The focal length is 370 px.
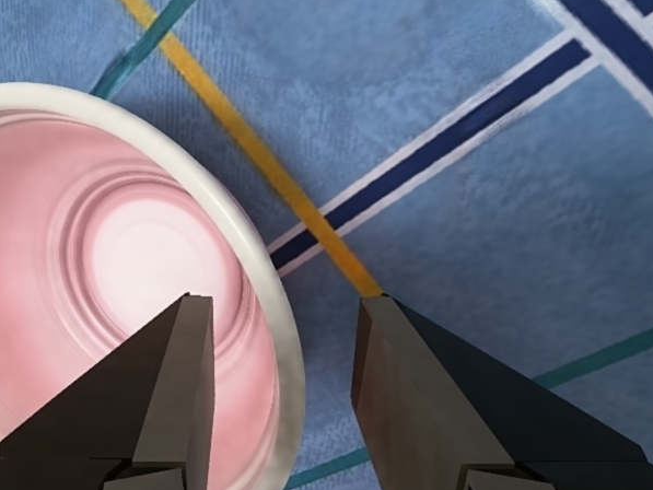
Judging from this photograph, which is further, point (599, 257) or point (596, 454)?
point (599, 257)

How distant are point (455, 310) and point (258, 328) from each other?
0.060 metres

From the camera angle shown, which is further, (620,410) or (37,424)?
(620,410)

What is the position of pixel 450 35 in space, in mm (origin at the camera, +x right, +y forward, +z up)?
(30, 102, 56)

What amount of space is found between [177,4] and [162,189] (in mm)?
57

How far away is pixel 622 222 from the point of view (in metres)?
0.116

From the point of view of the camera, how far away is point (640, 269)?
0.120 meters

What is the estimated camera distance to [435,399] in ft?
0.187

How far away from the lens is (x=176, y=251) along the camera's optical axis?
11.7 centimetres

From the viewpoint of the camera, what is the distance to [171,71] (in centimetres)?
10.4

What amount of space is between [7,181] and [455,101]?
0.425 feet

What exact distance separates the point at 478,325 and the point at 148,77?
12.9 centimetres

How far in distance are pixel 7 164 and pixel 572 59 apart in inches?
5.89

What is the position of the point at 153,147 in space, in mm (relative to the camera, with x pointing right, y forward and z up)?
(-31, 57, 17)

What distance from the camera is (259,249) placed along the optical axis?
0.063 meters

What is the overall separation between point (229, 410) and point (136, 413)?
7.0cm

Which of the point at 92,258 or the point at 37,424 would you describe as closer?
the point at 37,424

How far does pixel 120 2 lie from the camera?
0.318 ft

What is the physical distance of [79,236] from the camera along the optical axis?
118 mm

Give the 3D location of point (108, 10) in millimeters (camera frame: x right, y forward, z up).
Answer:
(-70, 97, 75)

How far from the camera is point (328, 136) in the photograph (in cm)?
11.1
